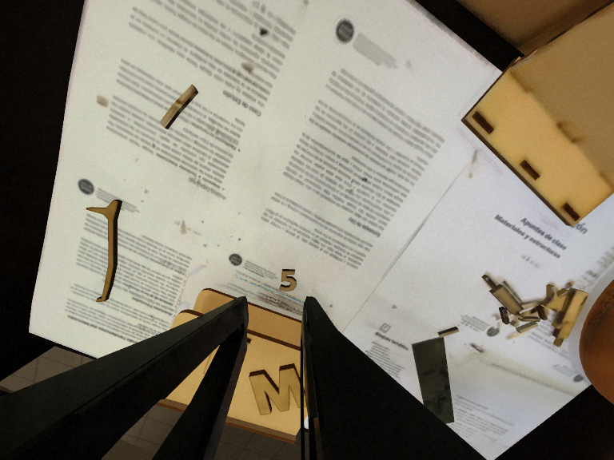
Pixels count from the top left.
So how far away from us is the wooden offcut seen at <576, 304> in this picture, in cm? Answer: Approximately 12.3 centimeters.
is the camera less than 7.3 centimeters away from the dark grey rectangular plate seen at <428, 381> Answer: No.
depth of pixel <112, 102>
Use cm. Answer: Approximately 9.6 centimeters.
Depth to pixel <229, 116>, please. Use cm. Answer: Approximately 9.7 centimeters.
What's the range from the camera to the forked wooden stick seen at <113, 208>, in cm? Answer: Approximately 10.8 centimeters.
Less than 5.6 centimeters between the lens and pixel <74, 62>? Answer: No.
